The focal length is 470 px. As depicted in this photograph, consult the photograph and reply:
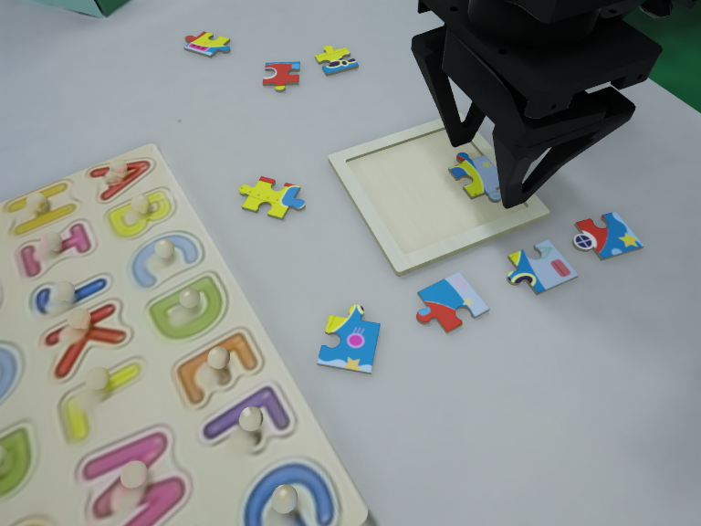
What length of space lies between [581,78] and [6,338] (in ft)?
1.001

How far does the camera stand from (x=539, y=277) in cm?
26.6

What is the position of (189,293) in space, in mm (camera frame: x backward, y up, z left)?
(-250, -16, 86)

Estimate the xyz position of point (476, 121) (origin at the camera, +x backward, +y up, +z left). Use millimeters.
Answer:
(-303, 91, -81)

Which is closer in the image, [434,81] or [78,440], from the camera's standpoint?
[78,440]

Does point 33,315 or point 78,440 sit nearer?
point 78,440

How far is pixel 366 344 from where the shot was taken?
0.246 m

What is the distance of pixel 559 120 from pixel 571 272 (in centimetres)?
10.0

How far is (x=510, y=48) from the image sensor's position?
0.202m

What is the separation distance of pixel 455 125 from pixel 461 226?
6.6 cm

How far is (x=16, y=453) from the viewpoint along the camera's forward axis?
216 millimetres

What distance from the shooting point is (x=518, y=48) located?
0.661 feet

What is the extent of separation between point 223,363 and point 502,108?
0.582 feet

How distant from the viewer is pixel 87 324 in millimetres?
247

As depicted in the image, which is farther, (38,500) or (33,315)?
(33,315)

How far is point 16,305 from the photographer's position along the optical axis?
26.1 cm

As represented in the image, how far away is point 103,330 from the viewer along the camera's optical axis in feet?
0.823

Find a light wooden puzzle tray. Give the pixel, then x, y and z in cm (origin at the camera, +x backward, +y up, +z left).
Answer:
(434,205), at (-29.8, 3.7, -5.4)
